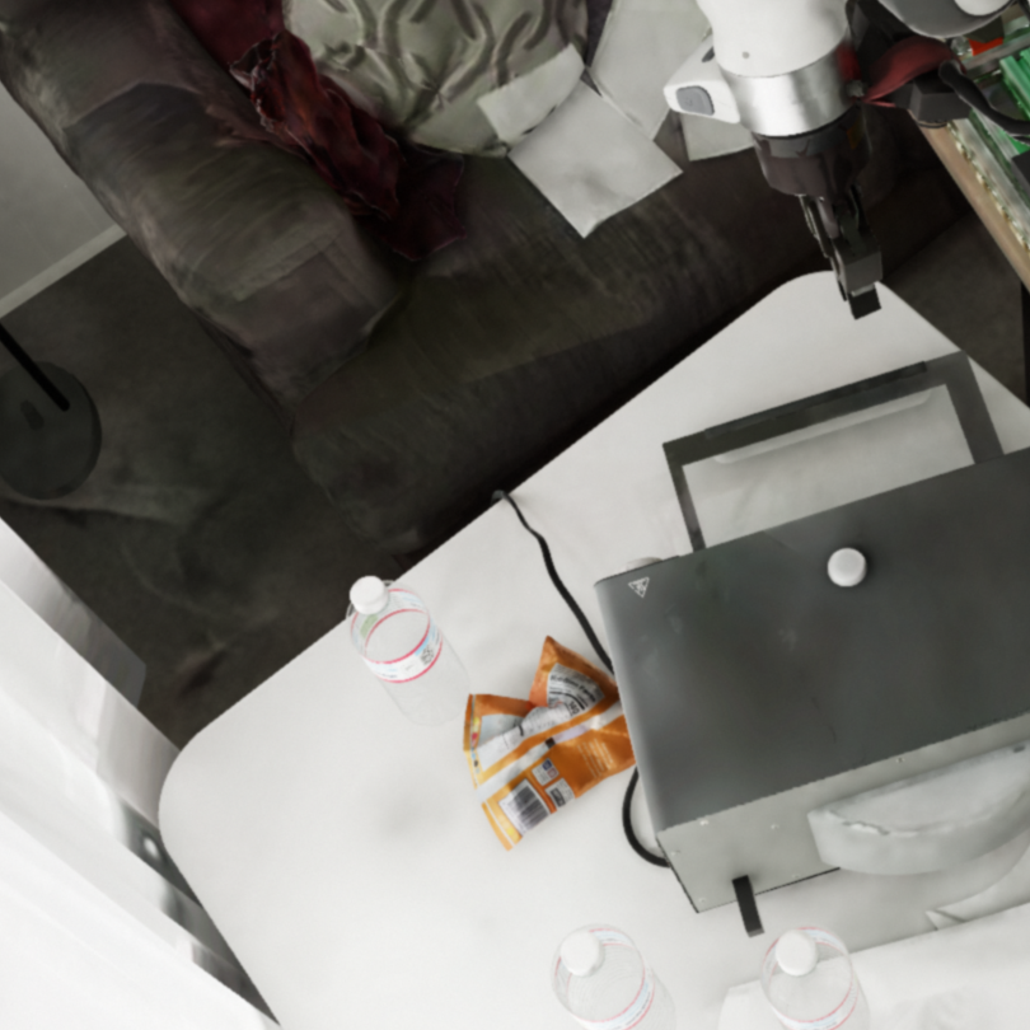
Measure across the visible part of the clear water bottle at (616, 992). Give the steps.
Actual size ≈ 6.3 cm
Edge pixels: (576, 1021), (651, 967)
Apparent size = √((651 − 576)² + (1021 − 967)²) = 92 px
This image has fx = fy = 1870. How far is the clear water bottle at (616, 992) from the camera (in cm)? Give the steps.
Distance = focal length × actual size ÷ apparent size = 1870 × 6.3 ÷ 92 = 128.1 cm
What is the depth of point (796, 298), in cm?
176.2
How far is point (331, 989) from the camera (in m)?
1.45
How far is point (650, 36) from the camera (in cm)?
242.4
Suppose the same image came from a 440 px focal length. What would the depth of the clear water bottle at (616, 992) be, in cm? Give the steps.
Distance = focal length × actual size ÷ apparent size = 440 × 6.3 ÷ 92 = 30.1 cm
